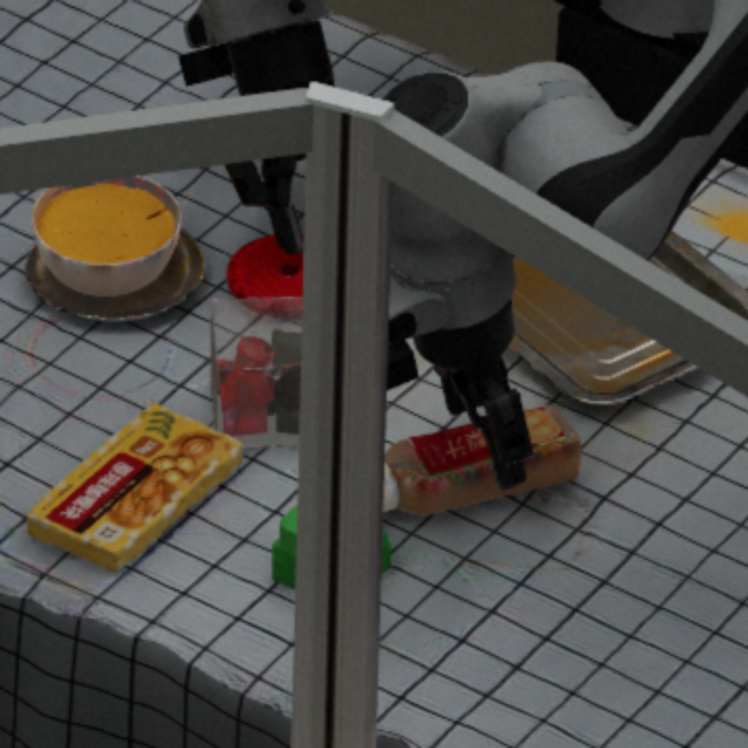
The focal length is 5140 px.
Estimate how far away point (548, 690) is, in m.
3.661
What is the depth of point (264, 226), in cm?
406.1
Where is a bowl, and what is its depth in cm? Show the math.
Location: (67, 270)
Edge pixels: (37, 248), (181, 228)
Size in pixels = sqrt((181 - 37)^2 + (248 - 228)^2) = 145 px
Physical size ≈ 11.6 cm
Distance = focal length * physical size / size in pixels = 5140 * 11.6 / 145 = 411.2 cm
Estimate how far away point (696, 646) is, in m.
3.696
